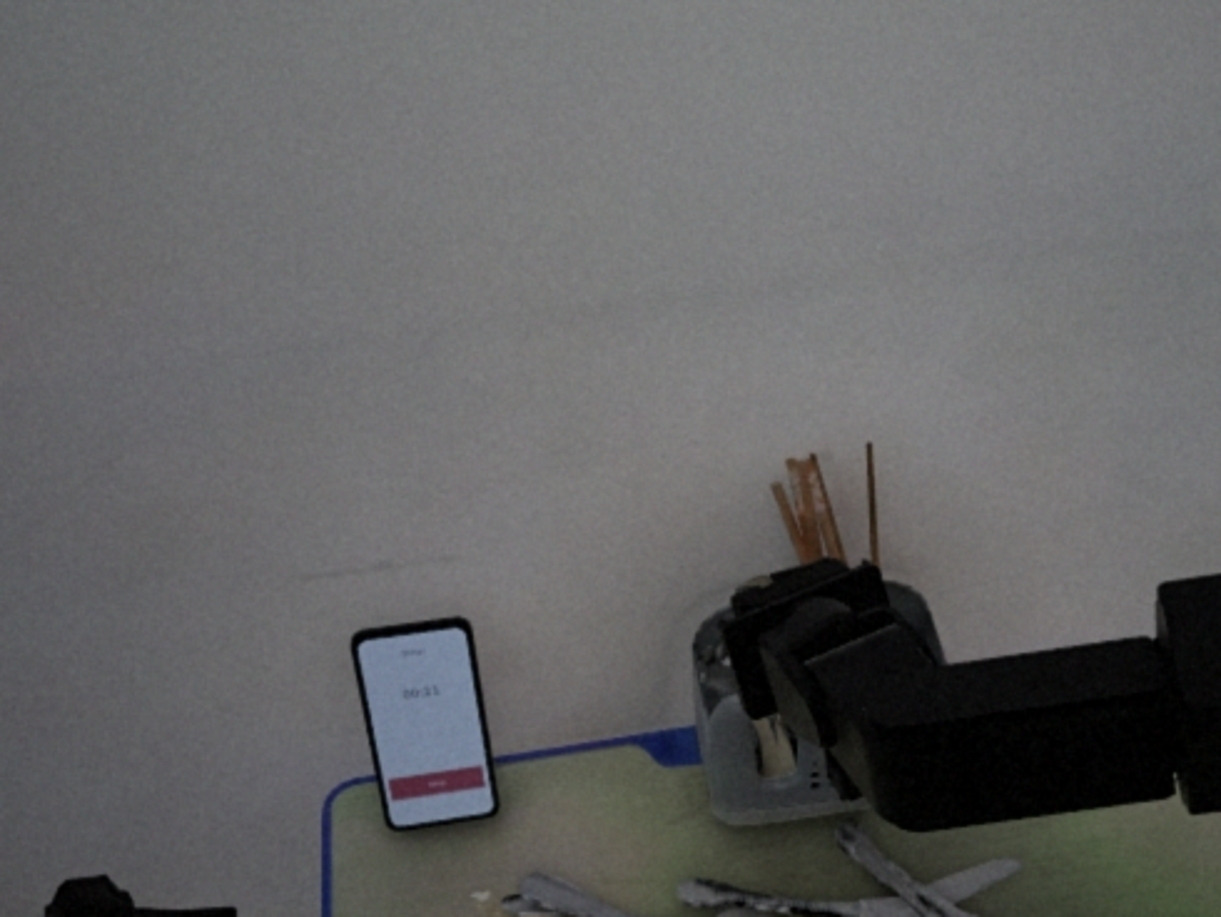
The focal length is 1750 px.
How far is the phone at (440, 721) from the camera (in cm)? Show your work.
Real size: about 8.0 cm
Opposite edges: (366, 733), (485, 714)
Size in the image = sqrt((485 - 366)^2 + (733 - 714)^2) = 121 px
Distance from the camera = focal length * real size / size in the image = 1750 * 8.0 / 121 = 115.7 cm
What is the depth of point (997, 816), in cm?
89.9
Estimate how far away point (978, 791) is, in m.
0.89
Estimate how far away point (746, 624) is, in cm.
101.0
